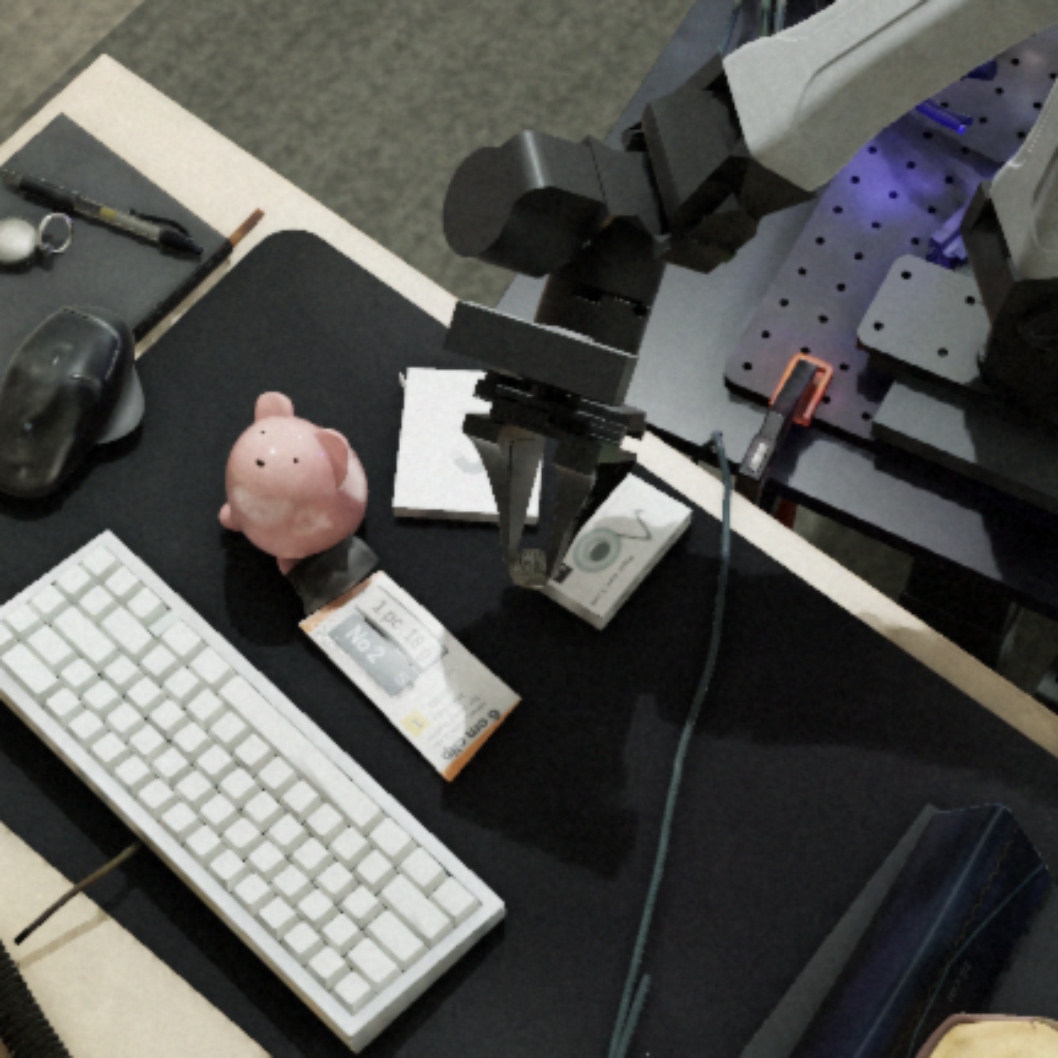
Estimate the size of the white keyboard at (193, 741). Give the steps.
Real size ≈ 32.1 cm
Edges: (35, 583), (434, 982)
Size in pixels = sqrt((434 - 35)^2 + (982 - 583)^2) = 564 px
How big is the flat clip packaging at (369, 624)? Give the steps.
Real size ≈ 14.5 cm
Edges: (303, 558), (484, 739)
Size in pixels = sqrt((484 - 303)^2 + (739 - 558)^2) = 256 px
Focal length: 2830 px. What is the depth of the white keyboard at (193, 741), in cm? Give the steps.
Depth = focal length * real size / size in pixels = 2830 * 32.1 / 564 = 161.1 cm
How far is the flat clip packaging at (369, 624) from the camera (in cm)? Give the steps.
Depth = focal length * real size / size in pixels = 2830 * 14.5 / 256 = 160.3 cm
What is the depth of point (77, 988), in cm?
151.9
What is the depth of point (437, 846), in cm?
151.6
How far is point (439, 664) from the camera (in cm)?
158.2
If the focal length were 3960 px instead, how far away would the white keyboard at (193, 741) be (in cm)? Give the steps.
Depth = focal length * real size / size in pixels = 3960 * 32.1 / 564 = 225.4 cm
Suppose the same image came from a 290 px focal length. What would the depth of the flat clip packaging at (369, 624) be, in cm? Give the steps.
Depth = focal length * real size / size in pixels = 290 * 14.5 / 256 = 16.4 cm
